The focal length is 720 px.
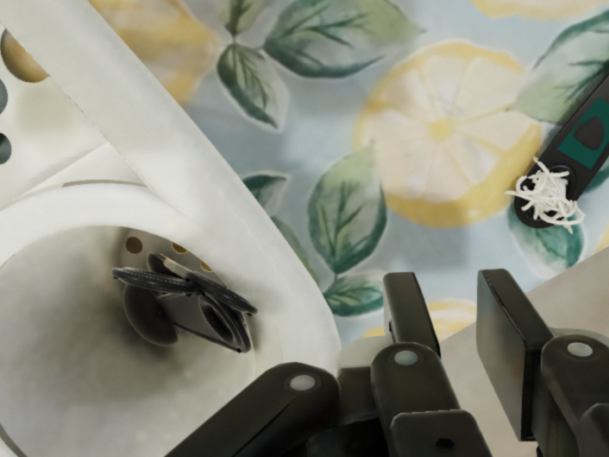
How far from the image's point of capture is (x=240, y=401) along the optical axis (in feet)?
0.373

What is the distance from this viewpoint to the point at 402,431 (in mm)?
98

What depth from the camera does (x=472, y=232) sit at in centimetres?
30.9

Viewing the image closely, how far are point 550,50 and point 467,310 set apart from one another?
0.115 metres

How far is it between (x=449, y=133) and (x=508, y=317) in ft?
0.550

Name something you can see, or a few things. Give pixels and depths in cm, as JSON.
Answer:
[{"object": "black small spoon", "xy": [604, 123], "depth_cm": 28.3}]

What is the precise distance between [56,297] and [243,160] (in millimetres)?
95

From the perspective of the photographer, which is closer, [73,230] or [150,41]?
[73,230]

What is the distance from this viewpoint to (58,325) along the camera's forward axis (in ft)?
0.905

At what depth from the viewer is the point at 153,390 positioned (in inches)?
11.35

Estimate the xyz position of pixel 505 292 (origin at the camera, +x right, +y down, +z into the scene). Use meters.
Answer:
(0.042, 0.014, 0.152)

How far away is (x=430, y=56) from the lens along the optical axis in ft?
0.951

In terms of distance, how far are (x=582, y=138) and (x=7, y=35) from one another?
0.240 meters

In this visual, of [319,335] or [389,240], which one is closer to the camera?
[319,335]

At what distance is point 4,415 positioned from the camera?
24.0 centimetres

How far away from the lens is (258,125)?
0.993ft

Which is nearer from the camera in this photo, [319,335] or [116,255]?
[319,335]

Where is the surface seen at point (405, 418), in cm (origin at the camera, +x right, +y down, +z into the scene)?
(1.4, 2.6, 10.0)
